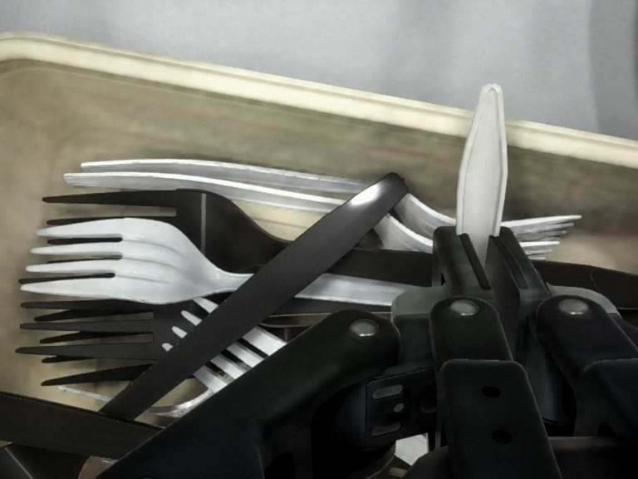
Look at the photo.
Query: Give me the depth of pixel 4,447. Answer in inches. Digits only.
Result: 7.5
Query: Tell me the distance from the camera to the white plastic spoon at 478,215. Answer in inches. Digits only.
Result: 6.2
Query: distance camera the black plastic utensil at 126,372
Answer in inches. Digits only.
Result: 8.7
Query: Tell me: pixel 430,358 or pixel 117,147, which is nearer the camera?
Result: pixel 430,358
